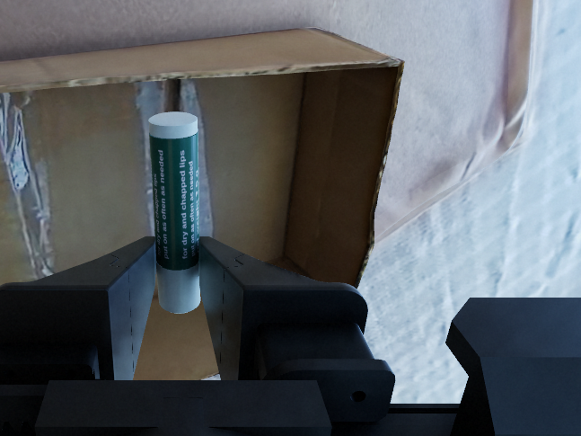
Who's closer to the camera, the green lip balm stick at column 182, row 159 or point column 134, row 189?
The green lip balm stick at column 182, row 159
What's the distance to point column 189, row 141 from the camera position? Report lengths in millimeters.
Approximately 155 millimetres
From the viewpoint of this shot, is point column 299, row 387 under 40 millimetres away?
No
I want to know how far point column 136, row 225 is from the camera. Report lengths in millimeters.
Approximately 284 millimetres
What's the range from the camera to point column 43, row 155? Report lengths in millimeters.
Approximately 229 millimetres
